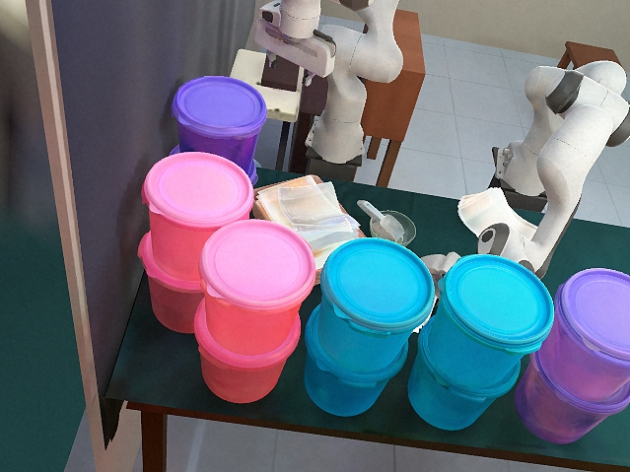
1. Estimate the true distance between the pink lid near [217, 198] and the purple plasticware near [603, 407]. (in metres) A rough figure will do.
Approx. 0.9m
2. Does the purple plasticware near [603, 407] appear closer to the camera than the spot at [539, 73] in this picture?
Yes
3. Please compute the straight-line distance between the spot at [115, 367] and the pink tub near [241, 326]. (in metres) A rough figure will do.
Approx. 0.4m
